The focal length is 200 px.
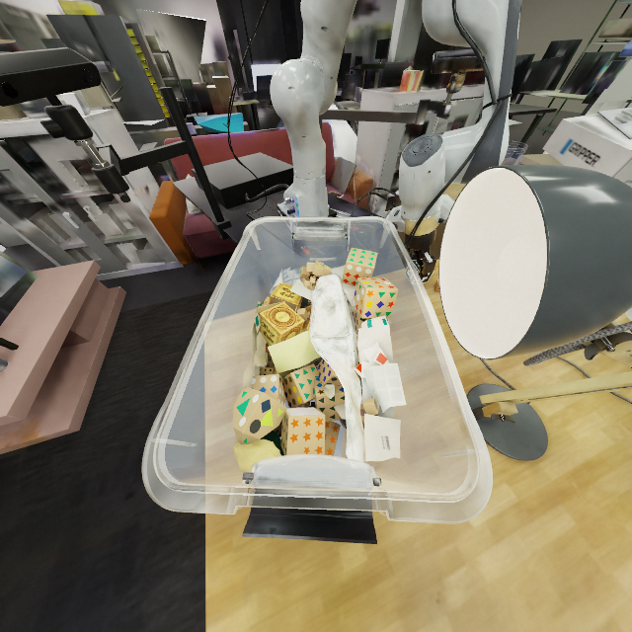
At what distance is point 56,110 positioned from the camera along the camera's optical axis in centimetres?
32.1

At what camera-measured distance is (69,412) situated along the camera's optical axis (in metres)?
1.096

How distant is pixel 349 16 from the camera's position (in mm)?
428

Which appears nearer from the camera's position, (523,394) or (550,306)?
(550,306)

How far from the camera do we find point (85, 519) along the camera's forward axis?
0.879 meters

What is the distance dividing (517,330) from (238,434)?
0.345 metres

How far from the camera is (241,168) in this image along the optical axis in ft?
3.554

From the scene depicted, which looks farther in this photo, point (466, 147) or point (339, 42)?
point (339, 42)

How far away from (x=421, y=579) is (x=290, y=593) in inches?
7.83

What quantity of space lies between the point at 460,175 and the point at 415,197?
10.8 centimetres

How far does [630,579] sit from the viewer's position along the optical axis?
0.300 metres

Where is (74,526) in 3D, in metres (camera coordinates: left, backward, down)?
(1.048, -0.867, 0.916)

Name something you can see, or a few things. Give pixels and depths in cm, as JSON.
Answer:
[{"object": "desk lamp", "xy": [566, 263], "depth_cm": 10.3}, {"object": "puzzle box", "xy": [273, 318], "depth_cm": 35.7}, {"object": "tan patterned cube", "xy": [378, 300], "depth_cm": 34.0}, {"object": "tan patterned polyhedron", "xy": [251, 408], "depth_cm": 28.6}, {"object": "square leaflet", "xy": [387, 431], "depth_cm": 30.2}]

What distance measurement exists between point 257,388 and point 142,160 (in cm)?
74.7

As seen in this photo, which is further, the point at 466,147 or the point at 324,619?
the point at 466,147

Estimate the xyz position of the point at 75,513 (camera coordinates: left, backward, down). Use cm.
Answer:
(107.4, -89.2, 88.4)

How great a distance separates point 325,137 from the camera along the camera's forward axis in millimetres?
1894

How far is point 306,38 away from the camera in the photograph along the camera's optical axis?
1.591 ft
